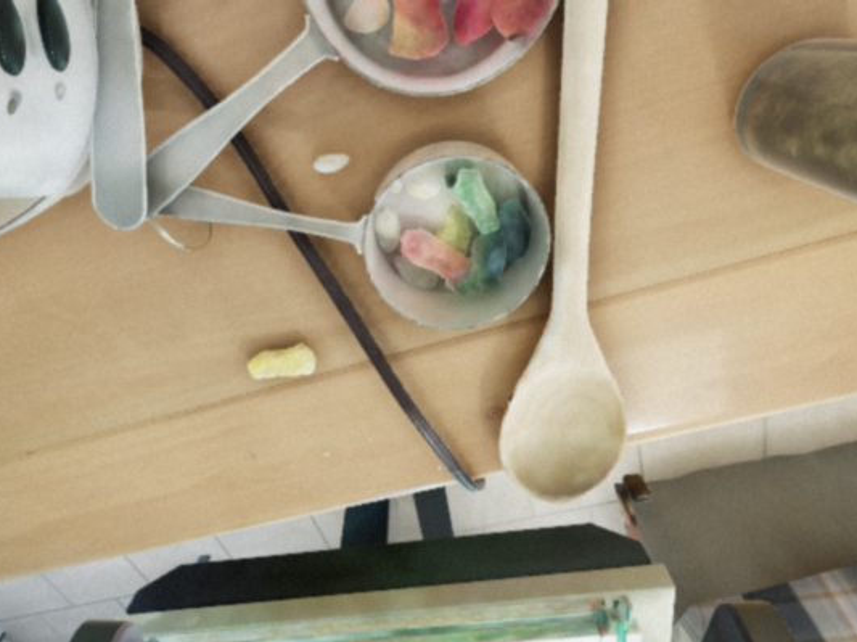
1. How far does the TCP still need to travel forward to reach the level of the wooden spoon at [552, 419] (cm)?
I'd say 12.4 centimeters.
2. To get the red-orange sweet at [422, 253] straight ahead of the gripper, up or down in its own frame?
For pointing at the red-orange sweet at [422, 253], the required vertical shift in gripper coordinates is up.
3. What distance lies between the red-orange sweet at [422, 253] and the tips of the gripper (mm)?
approx 125 millimeters
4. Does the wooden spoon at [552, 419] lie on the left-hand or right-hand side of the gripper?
It's right for the wooden spoon at [552, 419].
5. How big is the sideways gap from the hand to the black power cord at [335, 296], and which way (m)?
0.029 meters to the left, roughly.
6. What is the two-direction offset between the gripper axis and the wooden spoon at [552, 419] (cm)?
Go 6.2 centimeters to the right and 6.7 centimeters down.
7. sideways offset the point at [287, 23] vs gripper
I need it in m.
Should be 0.041 meters to the left.
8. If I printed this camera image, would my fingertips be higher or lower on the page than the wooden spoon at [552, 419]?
The fingertips are lower in the camera image.
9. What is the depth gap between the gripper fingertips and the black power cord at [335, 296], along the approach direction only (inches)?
4.6 inches forward.
